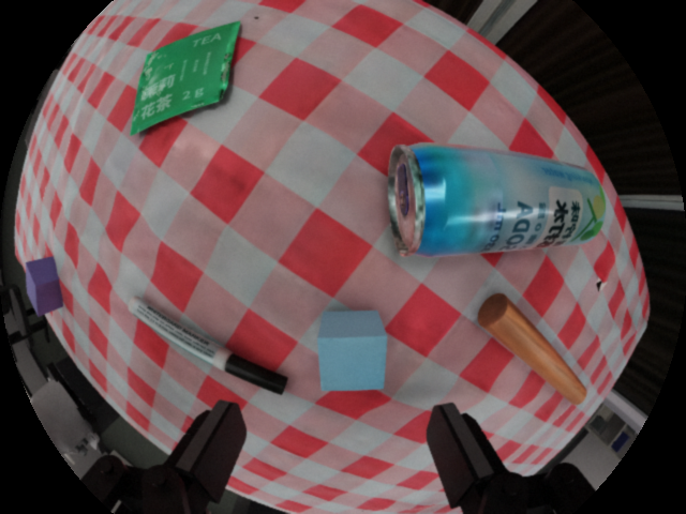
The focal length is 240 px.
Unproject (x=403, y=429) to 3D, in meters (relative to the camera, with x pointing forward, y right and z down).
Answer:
(0.167, 0.054, 0.154)

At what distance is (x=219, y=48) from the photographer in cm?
11.5

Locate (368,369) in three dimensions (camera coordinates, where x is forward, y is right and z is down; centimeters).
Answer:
(11.5, 1.3, 6.0)

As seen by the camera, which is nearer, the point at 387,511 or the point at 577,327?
the point at 577,327

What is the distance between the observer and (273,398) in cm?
15.6

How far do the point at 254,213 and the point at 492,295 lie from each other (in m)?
0.170

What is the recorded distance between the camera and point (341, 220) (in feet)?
0.464

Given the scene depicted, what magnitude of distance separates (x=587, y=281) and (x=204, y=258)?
1.119ft

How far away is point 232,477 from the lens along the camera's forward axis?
18.4cm

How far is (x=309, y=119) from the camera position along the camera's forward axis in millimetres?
130

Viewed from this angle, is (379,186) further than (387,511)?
No

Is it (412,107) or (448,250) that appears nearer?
(448,250)

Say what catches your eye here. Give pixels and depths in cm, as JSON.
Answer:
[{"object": "black marker cap", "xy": [268, 379], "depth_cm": 14.2}, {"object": "light blue cube", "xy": [348, 348], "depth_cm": 11.3}, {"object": "brown wooden rod", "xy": [494, 313], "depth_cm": 13.2}, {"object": "green flat packet", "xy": [178, 84], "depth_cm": 11.5}, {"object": "white marker", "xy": [202, 345], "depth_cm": 14.0}]

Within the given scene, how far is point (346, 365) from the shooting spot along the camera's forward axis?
0.377 ft

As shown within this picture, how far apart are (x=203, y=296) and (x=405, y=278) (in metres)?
0.140

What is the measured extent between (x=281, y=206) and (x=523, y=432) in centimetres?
35.7

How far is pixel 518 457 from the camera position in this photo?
0.188 meters

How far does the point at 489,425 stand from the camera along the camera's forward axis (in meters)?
0.171
